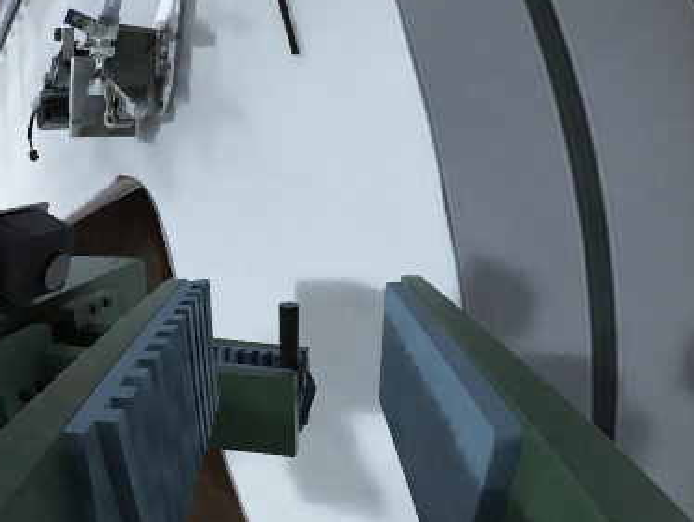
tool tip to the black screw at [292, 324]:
34 mm
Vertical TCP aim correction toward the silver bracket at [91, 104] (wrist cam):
Up
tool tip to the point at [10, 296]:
98 mm
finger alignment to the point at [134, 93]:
Left 124 mm and up 89 mm
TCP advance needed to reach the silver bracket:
293 mm
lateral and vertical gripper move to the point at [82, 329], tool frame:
Left 71 mm and down 21 mm
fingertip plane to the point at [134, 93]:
275 mm
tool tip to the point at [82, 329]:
94 mm
